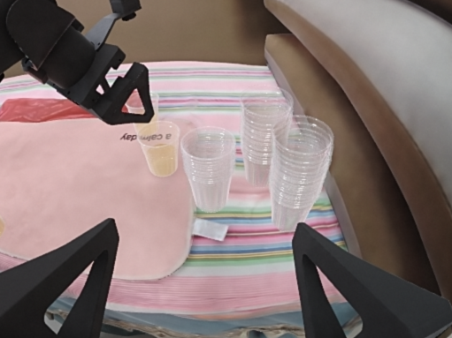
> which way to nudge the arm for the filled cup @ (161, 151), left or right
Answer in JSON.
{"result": "left"}
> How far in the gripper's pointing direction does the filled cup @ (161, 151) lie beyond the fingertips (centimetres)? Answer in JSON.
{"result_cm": 24}
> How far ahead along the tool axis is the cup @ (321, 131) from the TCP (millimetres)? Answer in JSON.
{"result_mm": 160}
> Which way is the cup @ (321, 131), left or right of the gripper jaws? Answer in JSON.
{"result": "right"}
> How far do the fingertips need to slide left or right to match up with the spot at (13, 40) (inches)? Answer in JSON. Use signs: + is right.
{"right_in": -6}
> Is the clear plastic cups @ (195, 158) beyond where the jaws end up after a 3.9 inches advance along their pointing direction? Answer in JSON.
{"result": true}
